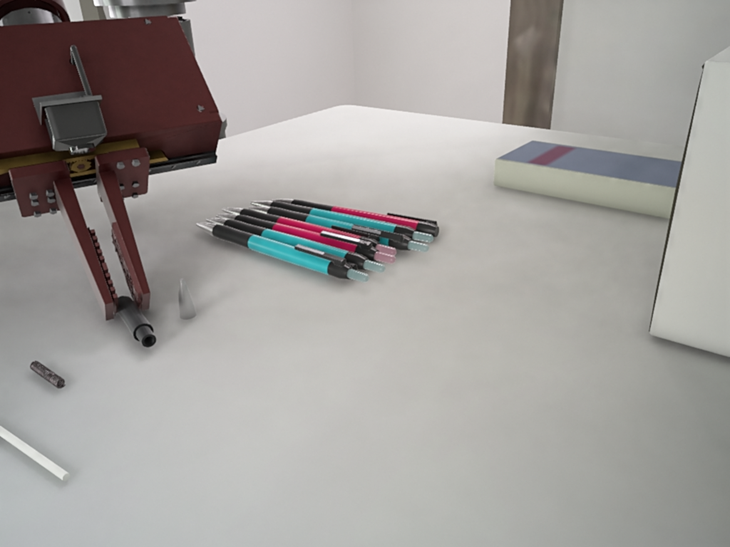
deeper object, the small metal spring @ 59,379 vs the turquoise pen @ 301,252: the turquoise pen
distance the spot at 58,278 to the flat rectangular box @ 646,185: 38 centimeters
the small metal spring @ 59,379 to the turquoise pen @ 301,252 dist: 15 centimeters
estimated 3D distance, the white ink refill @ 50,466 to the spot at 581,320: 24 centimeters
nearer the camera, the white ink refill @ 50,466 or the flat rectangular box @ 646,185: the white ink refill
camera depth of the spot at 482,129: 66 centimeters
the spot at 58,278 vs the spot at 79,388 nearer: the spot at 79,388
